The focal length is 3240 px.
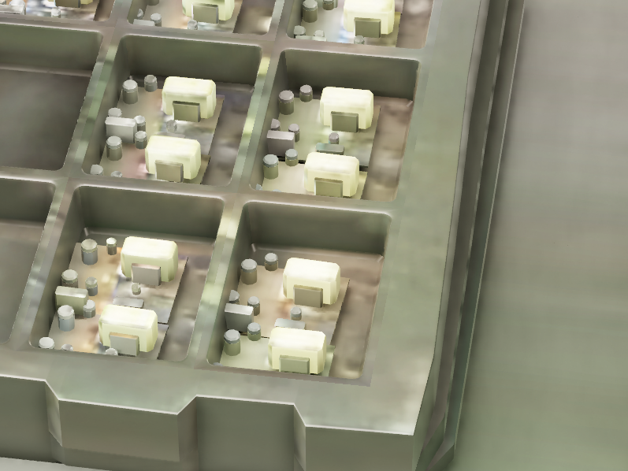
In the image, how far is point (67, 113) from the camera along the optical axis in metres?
1.372

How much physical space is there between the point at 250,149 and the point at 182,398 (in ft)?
0.479

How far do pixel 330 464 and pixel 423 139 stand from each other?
17.1 cm

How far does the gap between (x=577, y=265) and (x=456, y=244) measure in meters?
0.058

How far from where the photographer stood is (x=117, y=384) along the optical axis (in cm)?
121.9

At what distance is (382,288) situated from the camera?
1.258 m

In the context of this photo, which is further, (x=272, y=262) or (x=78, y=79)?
(x=78, y=79)

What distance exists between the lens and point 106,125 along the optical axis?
1.347m

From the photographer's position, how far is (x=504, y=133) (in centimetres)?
140.4

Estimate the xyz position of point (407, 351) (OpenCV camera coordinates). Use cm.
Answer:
(3.6, 4.4, 123.2)

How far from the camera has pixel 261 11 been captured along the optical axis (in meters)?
1.425

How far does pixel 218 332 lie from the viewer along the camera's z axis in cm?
125.1

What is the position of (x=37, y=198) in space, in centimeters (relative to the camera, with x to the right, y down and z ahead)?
(-11.2, -1.5, 131.1)

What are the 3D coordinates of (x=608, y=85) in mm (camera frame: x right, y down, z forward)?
(130, -66, 1430)

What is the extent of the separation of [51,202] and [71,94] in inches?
3.38

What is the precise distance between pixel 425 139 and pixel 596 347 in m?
0.110

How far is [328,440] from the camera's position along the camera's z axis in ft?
3.957

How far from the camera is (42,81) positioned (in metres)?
1.389

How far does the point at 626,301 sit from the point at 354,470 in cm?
16.9

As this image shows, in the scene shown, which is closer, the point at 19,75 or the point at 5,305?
the point at 5,305

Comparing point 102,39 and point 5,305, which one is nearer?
point 5,305
